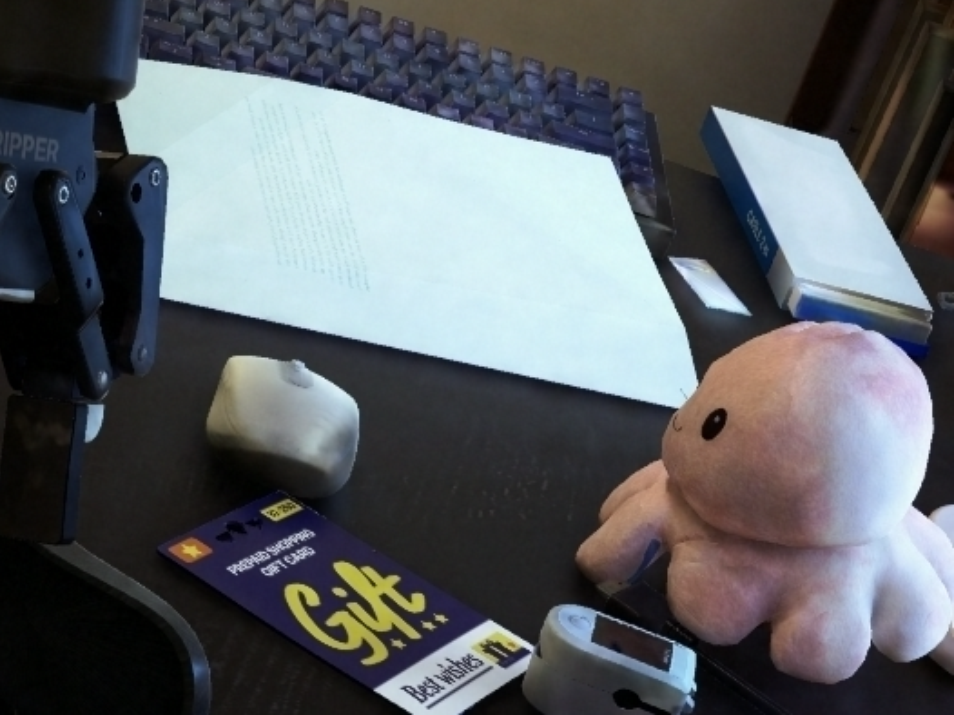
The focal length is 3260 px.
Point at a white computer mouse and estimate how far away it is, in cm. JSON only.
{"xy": [283, 423], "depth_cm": 133.3}
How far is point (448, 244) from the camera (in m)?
1.584
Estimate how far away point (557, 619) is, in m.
1.241
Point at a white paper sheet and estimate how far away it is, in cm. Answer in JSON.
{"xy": [387, 253], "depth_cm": 155.7}
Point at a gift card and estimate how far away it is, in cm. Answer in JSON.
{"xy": [303, 552], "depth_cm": 129.3}
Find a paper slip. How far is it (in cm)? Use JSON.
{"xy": [715, 291], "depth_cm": 170.0}
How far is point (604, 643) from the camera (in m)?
1.236
